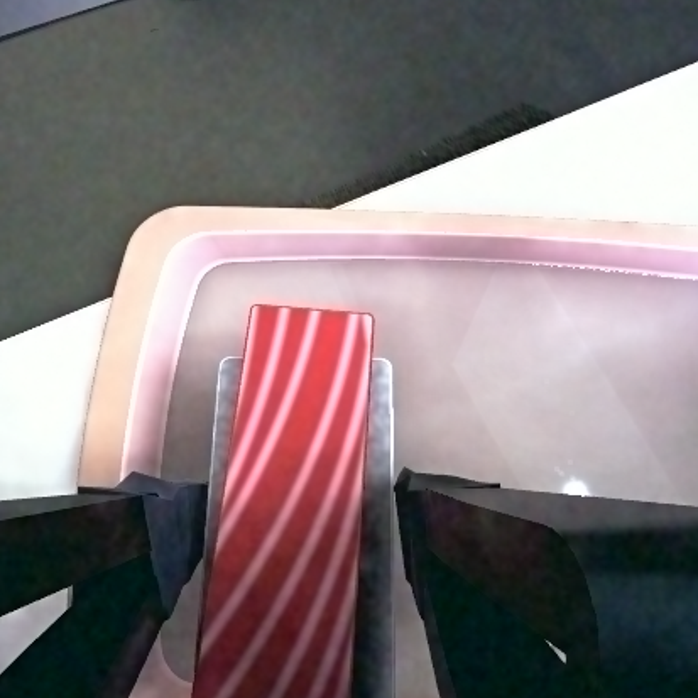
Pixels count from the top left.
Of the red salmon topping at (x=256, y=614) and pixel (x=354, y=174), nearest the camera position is the red salmon topping at (x=256, y=614).
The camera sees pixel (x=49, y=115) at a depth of 0.203 metres.
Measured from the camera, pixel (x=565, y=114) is 0.213 metres away.
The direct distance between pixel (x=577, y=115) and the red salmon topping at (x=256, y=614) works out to 0.195 metres.
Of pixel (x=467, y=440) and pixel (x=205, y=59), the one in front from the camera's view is pixel (x=467, y=440).
